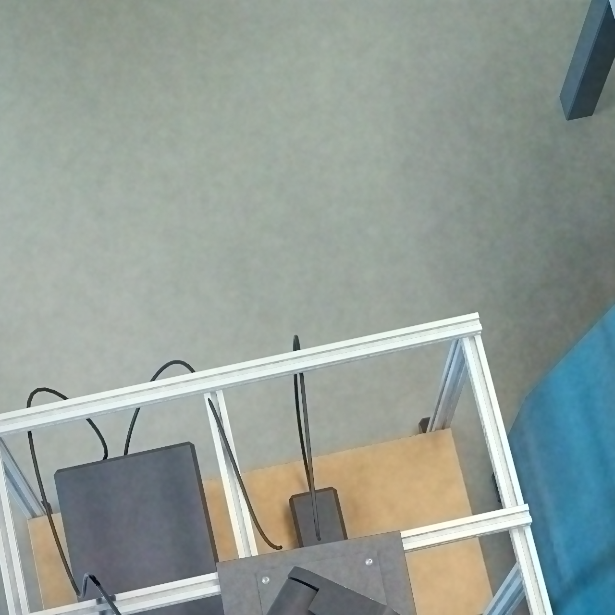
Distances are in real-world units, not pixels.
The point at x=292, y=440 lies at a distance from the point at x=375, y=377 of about 0.14 m.
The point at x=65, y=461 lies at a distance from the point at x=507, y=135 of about 0.77 m.
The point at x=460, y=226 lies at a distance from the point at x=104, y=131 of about 0.52 m.
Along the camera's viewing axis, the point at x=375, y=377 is 2.71 m out.
